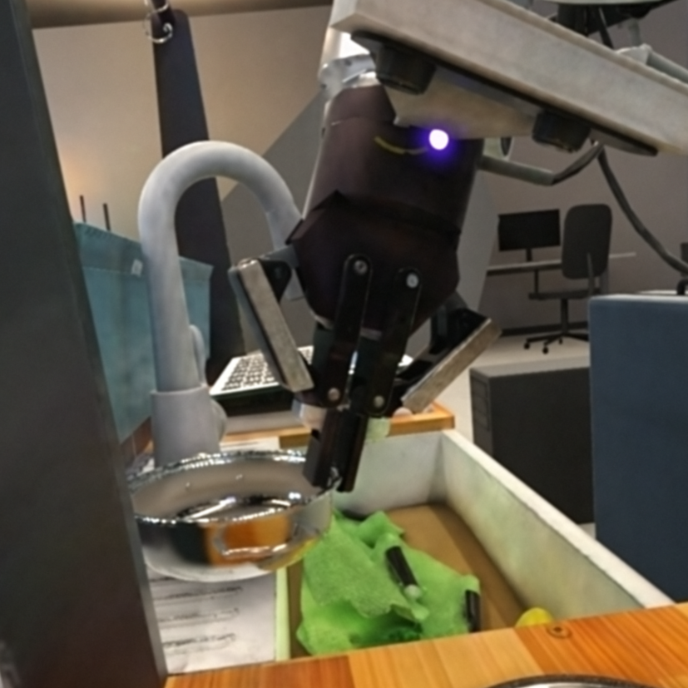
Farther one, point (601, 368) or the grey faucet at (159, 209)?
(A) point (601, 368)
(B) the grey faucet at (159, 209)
A
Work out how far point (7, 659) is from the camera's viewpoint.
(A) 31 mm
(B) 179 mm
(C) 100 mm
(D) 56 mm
B
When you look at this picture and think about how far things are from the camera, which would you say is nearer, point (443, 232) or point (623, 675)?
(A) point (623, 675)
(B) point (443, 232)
A
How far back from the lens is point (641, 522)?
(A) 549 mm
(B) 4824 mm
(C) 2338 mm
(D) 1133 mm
D
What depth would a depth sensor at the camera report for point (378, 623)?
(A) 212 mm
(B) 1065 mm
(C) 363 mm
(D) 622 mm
C
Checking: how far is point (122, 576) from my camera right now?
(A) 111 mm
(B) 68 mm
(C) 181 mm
C
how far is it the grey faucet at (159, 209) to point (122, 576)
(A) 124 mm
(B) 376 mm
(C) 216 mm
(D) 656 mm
C
